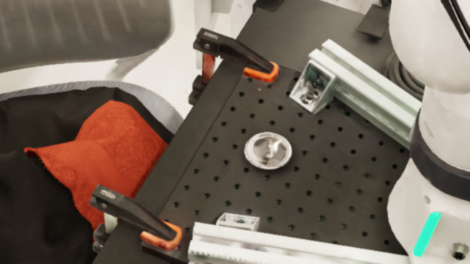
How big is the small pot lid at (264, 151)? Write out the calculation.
Real size ≈ 5.4 cm
Edge pixels: (243, 151), (291, 151)
Apparent size = 291 - 243 = 48 px
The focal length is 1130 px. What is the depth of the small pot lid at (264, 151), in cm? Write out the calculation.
Depth = focal length · real size / apparent size = 1130 · 5.4 / 48 = 127.1 cm
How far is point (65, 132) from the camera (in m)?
1.478
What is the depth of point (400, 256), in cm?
116.6
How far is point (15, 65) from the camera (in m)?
1.681
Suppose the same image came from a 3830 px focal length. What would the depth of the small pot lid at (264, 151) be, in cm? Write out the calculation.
Depth = focal length · real size / apparent size = 3830 · 5.4 / 48 = 430.9 cm
